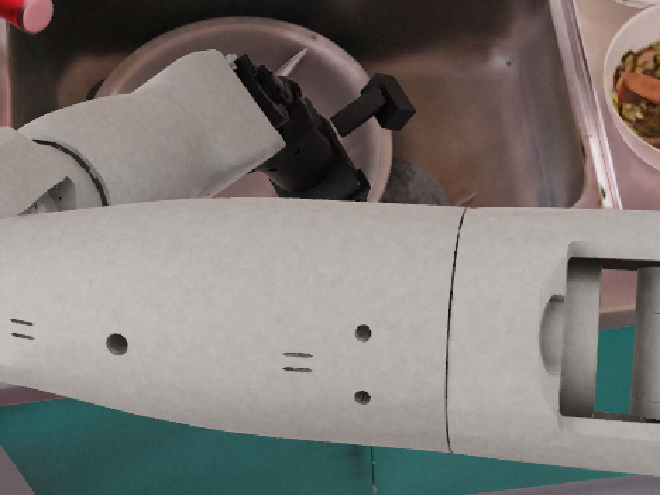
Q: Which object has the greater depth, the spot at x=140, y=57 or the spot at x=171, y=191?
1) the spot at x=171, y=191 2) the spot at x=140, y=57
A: 2
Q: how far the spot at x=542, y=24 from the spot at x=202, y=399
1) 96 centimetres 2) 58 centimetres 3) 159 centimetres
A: 1
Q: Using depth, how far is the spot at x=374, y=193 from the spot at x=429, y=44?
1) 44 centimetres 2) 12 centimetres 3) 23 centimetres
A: 3
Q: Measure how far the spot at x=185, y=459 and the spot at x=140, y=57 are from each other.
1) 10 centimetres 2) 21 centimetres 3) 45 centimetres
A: 3
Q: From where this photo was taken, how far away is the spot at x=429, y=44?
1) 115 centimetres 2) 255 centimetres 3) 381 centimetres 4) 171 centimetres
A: 4
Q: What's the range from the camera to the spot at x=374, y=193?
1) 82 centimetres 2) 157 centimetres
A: 2
